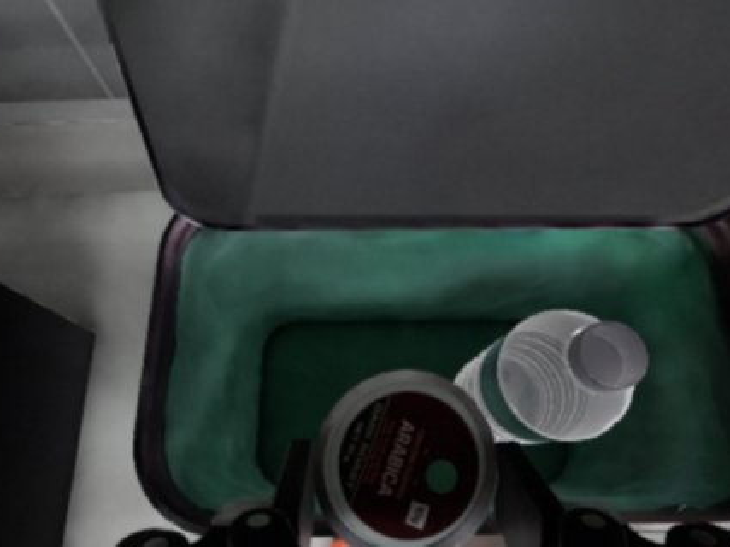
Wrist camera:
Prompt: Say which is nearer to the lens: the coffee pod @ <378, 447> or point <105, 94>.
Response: The coffee pod @ <378, 447>

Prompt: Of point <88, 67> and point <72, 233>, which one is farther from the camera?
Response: Point <72, 233>

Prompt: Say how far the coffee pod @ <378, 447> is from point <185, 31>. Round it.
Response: 5 inches

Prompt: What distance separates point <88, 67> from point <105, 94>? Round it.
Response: 1 inch

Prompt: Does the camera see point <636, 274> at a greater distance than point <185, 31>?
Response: Yes

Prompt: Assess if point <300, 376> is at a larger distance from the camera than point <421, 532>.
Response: Yes

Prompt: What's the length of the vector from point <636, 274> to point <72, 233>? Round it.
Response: 17 inches

